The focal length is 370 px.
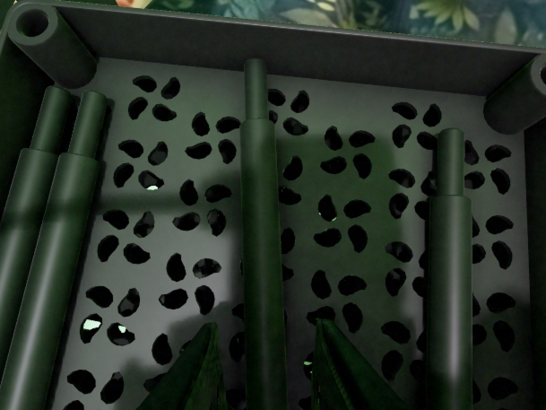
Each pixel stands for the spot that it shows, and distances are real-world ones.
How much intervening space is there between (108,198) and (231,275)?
0.159 ft

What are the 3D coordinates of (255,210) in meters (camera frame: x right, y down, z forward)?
(-0.005, 0.002, 0.109)

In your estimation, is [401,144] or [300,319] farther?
[401,144]

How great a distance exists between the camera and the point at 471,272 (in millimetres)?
107

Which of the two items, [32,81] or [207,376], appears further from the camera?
[32,81]

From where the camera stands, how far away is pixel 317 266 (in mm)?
117

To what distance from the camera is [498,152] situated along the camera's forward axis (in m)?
0.141

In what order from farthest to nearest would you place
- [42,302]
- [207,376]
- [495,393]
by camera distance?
[495,393] > [42,302] > [207,376]

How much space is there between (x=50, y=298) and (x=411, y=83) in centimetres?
13.2

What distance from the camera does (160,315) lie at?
4.47 inches

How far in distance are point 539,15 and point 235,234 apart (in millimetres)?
628

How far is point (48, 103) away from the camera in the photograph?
11.9 centimetres

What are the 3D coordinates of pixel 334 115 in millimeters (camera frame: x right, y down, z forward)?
(21, -31, 128)

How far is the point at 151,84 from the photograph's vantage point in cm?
14.9

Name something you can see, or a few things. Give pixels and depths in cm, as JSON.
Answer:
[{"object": "long black rod", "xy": [263, 322], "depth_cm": 10.2}]

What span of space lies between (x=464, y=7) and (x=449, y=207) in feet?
1.821

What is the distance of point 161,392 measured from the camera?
0.209 feet

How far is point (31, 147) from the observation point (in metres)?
0.116
